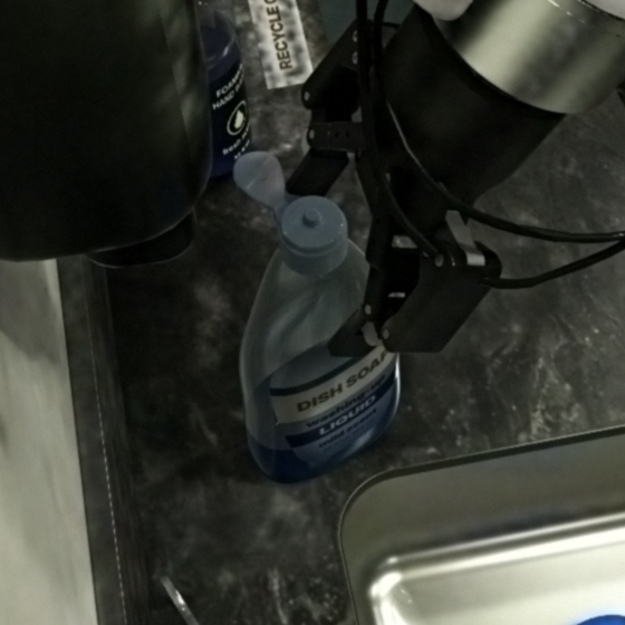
[INFO] point (391, 319) distance from the clear bottle at (317, 404): 5 inches
[INFO] lens-to-point (555, 119) distance: 19 inches
[INFO] camera depth of the clear bottle at (317, 404): 25 inches
[INFO] far object point (464, 46) vs point (551, 369): Point (551, 369)
[INFO] which farther point (248, 566) vs point (391, 319): Point (248, 566)
[INFO] point (478, 467) → point (551, 369) length: 3 inches
